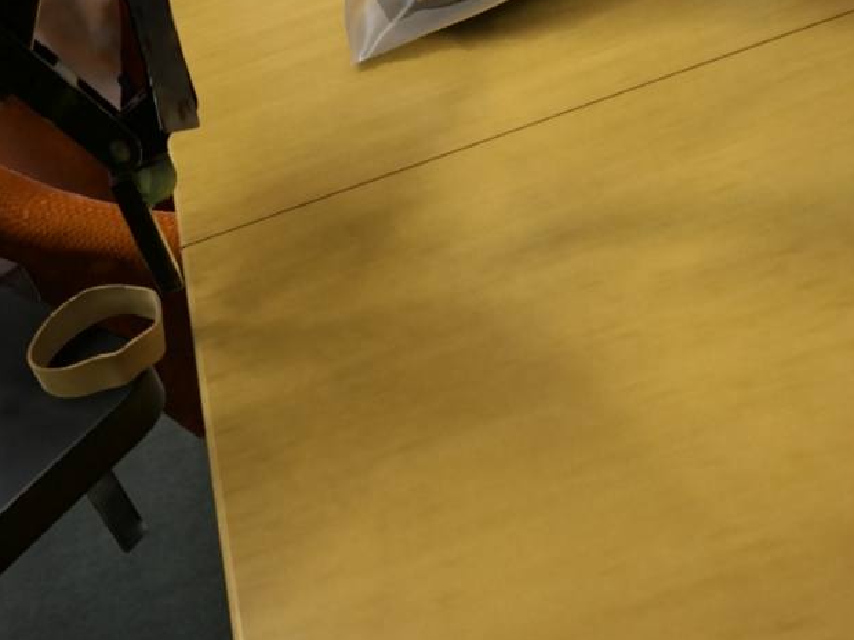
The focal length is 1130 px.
Give me the width of the brown ring, please.
a: 1.7 inches
b: 5.6 inches
c: 3.1 inches

a

How far is the brown ring from where the picture was taken?
a: 13.2 inches
b: 55.1 inches
c: 27.0 inches

a

